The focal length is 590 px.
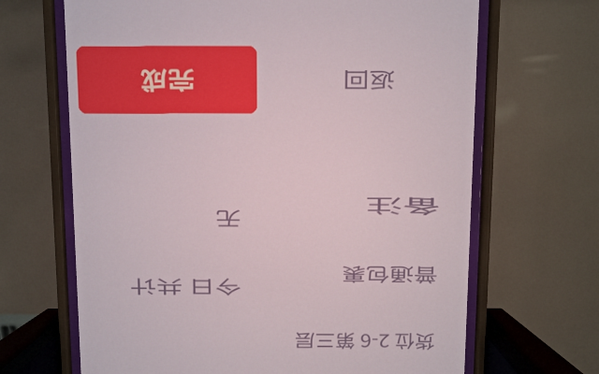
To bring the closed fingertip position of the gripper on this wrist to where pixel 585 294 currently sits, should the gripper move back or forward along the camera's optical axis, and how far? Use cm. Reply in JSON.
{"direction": "forward", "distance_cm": 7.2}

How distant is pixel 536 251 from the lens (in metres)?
0.20

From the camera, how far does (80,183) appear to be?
0.10 m

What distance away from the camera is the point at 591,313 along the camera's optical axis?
8.11 inches

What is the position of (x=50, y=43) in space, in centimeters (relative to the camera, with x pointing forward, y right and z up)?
(10.2, -4.3, 2.5)

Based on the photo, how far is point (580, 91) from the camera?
0.648ft

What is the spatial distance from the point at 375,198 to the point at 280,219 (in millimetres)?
17

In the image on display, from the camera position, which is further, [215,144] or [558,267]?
[558,267]

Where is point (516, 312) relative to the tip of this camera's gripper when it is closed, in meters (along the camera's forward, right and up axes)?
(0.073, 0.080, -0.011)

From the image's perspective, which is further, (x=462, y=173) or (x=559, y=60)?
(x=559, y=60)

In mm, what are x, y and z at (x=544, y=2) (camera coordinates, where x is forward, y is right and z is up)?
(194, 80, 60)

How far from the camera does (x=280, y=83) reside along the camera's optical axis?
0.338 ft

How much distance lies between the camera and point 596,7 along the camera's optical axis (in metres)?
0.19

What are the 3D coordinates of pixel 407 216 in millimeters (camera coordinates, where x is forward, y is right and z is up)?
(106, 19, -5)

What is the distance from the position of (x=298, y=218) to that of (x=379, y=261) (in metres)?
0.02

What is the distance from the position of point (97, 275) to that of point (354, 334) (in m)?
0.05

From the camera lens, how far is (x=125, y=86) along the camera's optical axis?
0.338 ft

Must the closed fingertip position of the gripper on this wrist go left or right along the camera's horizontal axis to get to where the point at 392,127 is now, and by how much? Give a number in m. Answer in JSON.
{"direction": "right", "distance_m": 0.021}

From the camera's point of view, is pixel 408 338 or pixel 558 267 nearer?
pixel 408 338

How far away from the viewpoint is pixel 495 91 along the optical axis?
0.10 metres

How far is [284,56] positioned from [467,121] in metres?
0.03

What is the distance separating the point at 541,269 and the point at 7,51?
19.4 cm

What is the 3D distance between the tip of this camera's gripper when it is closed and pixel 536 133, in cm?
11.9

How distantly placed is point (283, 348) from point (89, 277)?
3.8 cm

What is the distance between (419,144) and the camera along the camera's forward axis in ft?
0.34
